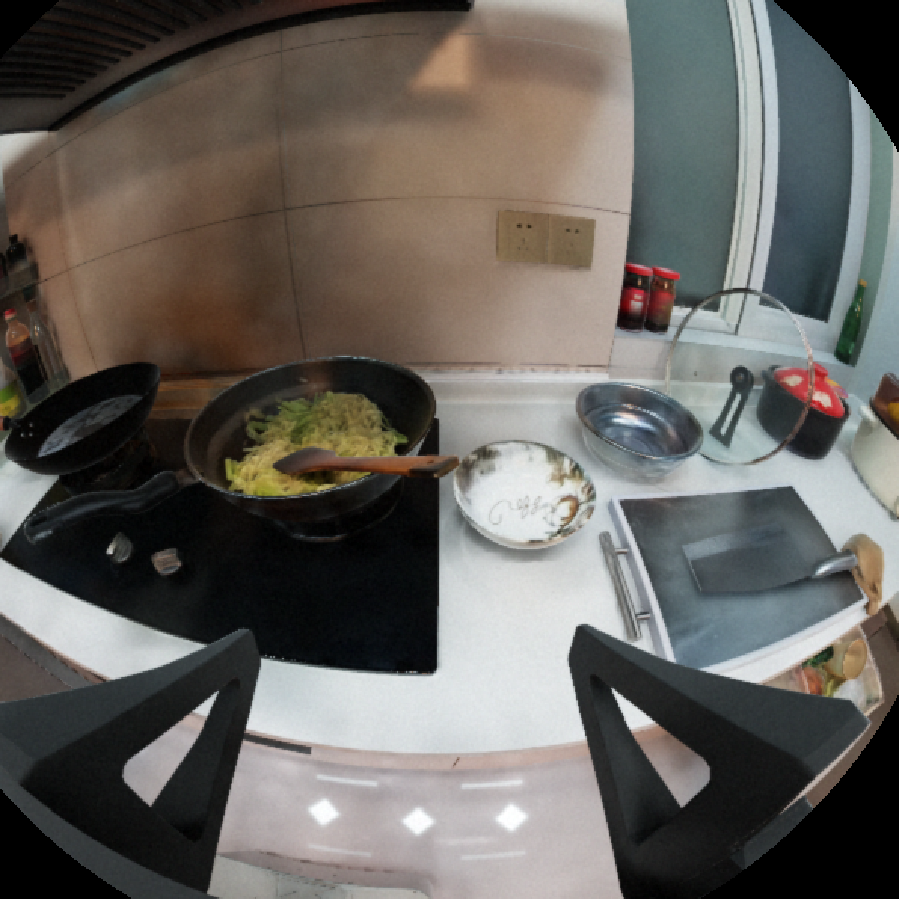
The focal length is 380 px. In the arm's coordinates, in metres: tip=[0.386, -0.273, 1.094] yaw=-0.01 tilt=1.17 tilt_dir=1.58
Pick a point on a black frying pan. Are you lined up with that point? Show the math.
Black frying pan: at (202, 441)
Going straight down, the gripper lands at: (428, 785)
Error right in the picture ≈ -0.275 m
Error up in the picture ≈ 0.306 m
Picture right, in the arm's axes = (cos(yaw), sin(yaw)) = (cos(-0.01), sin(-0.01)) = (1.000, -0.010)
Picture up, in the arm's axes = (-sin(yaw), cos(yaw)) = (0.010, 1.000)
Move = error right * picture right + error up * picture up = -0.275 * (1.000, -0.010) + 0.306 * (0.010, 1.000) = (-0.272, 0.309) m
New position = tip + move = (0.386, -0.273) + (-0.272, 0.309) = (0.114, 0.036) m
Length of the move = sqrt((-0.272)^2 + 0.309^2) = 0.412 m
Lined up (within 0.02 m)? 0.412 >= 0.02, so no
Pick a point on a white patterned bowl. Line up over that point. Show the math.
White patterned bowl: at (512, 512)
Going straight down, the gripper lands at: (428, 785)
Error right in the picture ≈ 0.116 m
Error up in the picture ≈ 0.291 m
Picture right, in the arm's axes = (cos(yaw), sin(yaw)) = (cos(-0.01), sin(-0.01)) = (1.000, -0.010)
Picture up, in the arm's axes = (-sin(yaw), cos(yaw)) = (0.010, 1.000)
Move = error right * picture right + error up * picture up = 0.116 * (1.000, -0.010) + 0.291 * (0.010, 1.000) = (0.119, 0.290) m
New position = tip + move = (0.386, -0.273) + (0.119, 0.290) = (0.505, 0.017) m
Length of the move = sqrt(0.119^2 + 0.290^2) = 0.313 m
Lined up before the move (within 0.02 m)? 0.313 >= 0.02, so no
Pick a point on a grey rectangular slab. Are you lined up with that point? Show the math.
Grey rectangular slab: at (708, 622)
Going straight down, the gripper lands at: (428, 785)
Error right in the picture ≈ 0.313 m
Error up in the picture ≈ 0.084 m
Picture right, in the arm's axes = (cos(yaw), sin(yaw)) = (cos(-0.01), sin(-0.01)) = (1.000, -0.010)
Picture up, in the arm's axes = (-sin(yaw), cos(yaw)) = (0.010, 1.000)
Move = error right * picture right + error up * picture up = 0.313 * (1.000, -0.010) + 0.084 * (0.010, 1.000) = (0.314, 0.081) m
New position = tip + move = (0.386, -0.273) + (0.314, 0.081) = (0.700, -0.192) m
Length of the move = sqrt(0.314^2 + 0.081^2) = 0.324 m
Lined up (within 0.02 m)? 0.324 >= 0.02, so no
